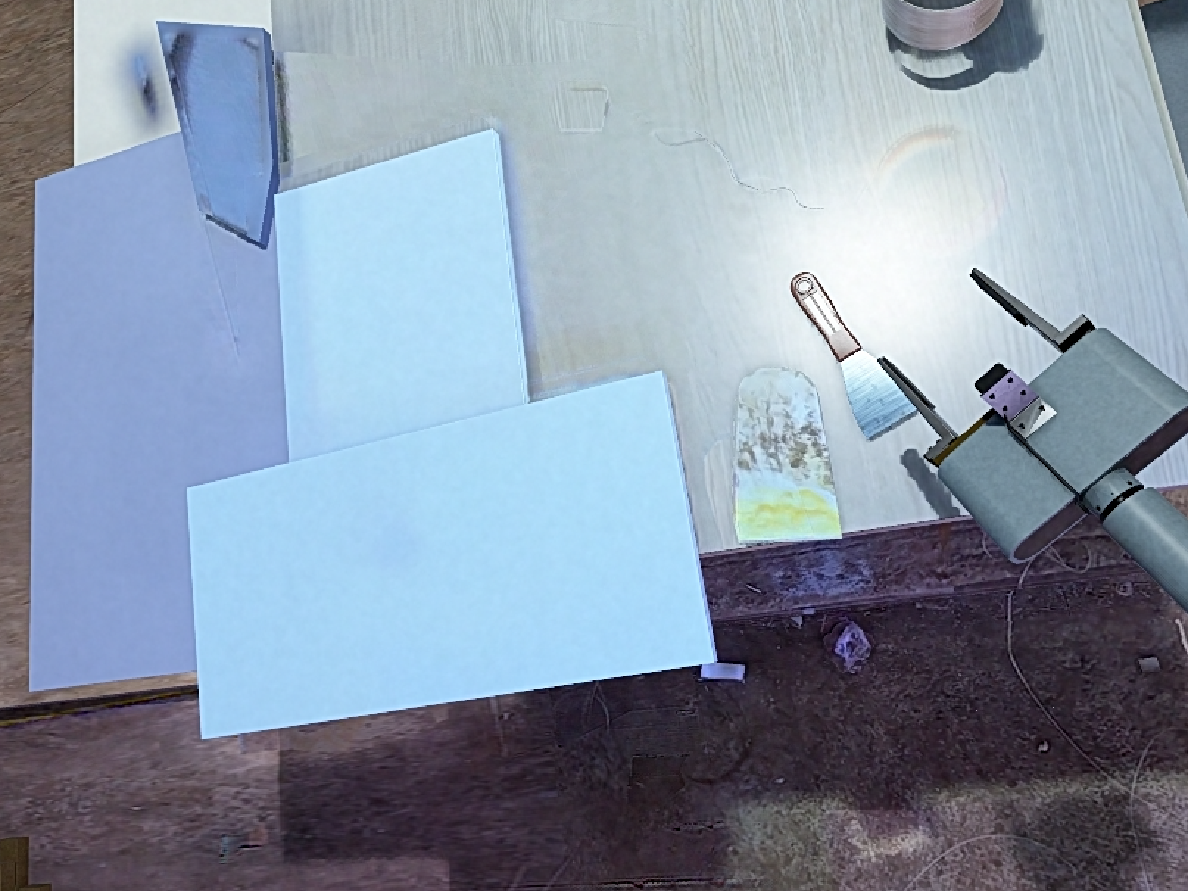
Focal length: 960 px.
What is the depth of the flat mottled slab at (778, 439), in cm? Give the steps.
Physical span ~ 17.3 cm
Endpoints: (772, 366), (788, 541)
Span in the image = sqrt((788 - 772)**2 + (541 - 366)**2) = 176 px
Depth = focal length * physical span / span in the image = 960 * 17.3 / 176 = 94.4 cm
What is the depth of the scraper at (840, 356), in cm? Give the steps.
Physical span ~ 16.3 cm
Endpoints: (790, 291), (892, 423)
Span in the image = sqrt((892 - 790)**2 + (423 - 291)**2) = 167 px
Depth = focal length * physical span / span in the image = 960 * 16.3 / 167 = 93.7 cm
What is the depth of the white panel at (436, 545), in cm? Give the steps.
Physical span ~ 28.6 cm
Endpoints: (419, 430), (459, 700)
Span in the image = sqrt((459 - 419)**2 + (700 - 430)**2) = 273 px
Depth = focal length * physical span / span in the image = 960 * 28.6 / 273 = 100.6 cm
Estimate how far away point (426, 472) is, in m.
1.030
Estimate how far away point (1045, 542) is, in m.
0.686
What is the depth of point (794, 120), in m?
0.995
